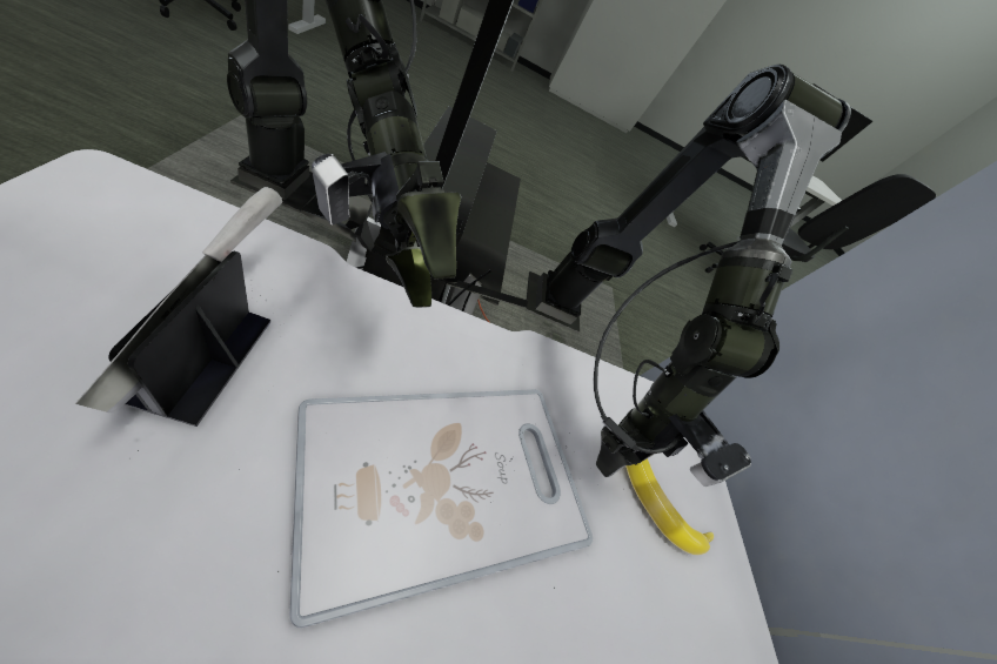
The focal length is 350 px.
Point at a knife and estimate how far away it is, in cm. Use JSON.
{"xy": [105, 396], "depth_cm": 29.1}
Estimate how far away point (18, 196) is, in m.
0.461
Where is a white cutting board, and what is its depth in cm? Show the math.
Position in the image: (470, 477)
Opposite edges: (294, 517), (559, 441)
Span in the image = √((559 − 294)² + (517 − 441)²) = 276 px
Physical span ≈ 36.3 cm
Depth = focal length × physical span ÷ span in the image = 350 × 36.3 ÷ 276 = 46.0 cm
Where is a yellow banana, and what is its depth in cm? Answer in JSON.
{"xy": [700, 541], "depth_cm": 49.8}
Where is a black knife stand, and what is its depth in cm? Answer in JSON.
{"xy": [227, 329], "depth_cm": 43.6}
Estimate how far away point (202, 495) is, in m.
0.355
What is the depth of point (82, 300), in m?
0.418
